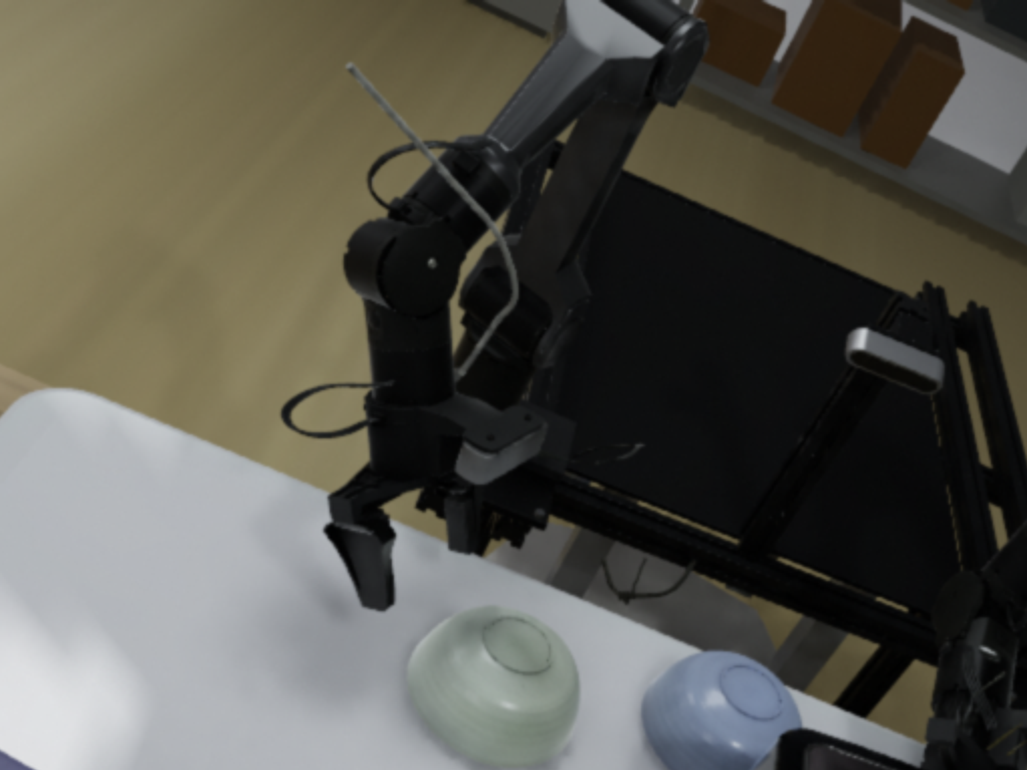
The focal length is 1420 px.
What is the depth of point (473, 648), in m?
0.99
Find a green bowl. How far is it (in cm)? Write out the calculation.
Pixel: (505, 684)
Edge pixels: (438, 626), (561, 749)
Apparent size = √((561 - 438)² + (749 - 626)²) = 174 px
Real size ≈ 12.5 cm
Depth = focal length × real size / apparent size = 1420 × 12.5 / 174 = 102.0 cm
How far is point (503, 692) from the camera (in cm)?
98.1
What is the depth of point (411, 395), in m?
0.95
